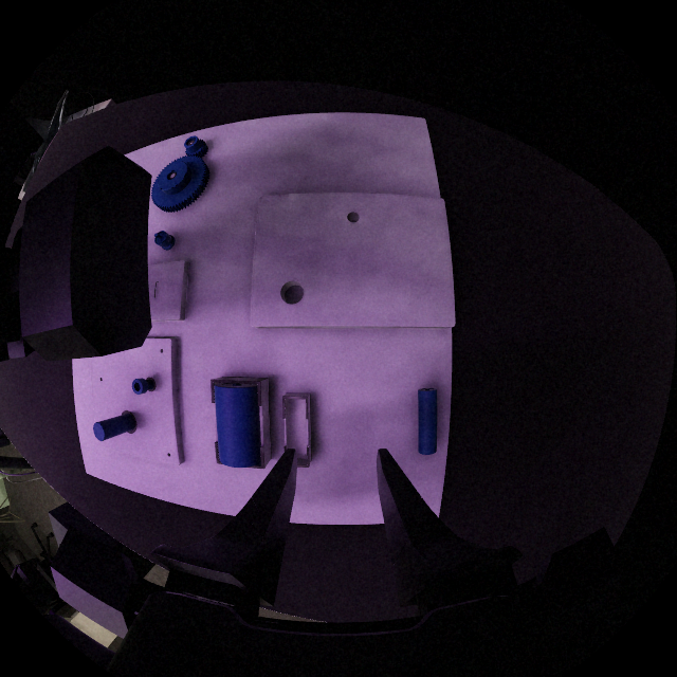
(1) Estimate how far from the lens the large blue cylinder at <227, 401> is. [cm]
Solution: ~17.3 centimetres
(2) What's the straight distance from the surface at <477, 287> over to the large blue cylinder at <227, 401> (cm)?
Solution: ~21.2 centimetres
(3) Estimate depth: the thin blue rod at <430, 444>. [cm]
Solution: ~18.8 centimetres
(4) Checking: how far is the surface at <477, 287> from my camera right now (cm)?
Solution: ~21.2 centimetres
